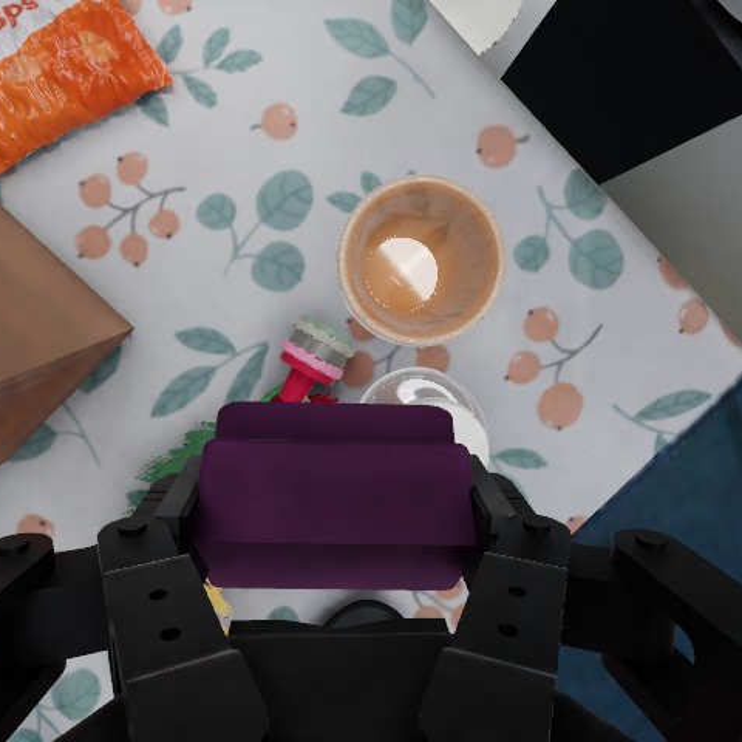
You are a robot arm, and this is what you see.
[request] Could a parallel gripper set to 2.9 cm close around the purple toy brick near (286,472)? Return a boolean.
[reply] false
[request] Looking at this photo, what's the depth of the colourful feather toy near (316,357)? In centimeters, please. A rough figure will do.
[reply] 32 cm
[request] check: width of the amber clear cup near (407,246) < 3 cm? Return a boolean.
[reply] false
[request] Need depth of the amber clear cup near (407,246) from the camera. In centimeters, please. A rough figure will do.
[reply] 34 cm
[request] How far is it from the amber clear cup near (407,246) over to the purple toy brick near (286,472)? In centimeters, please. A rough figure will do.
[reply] 23 cm
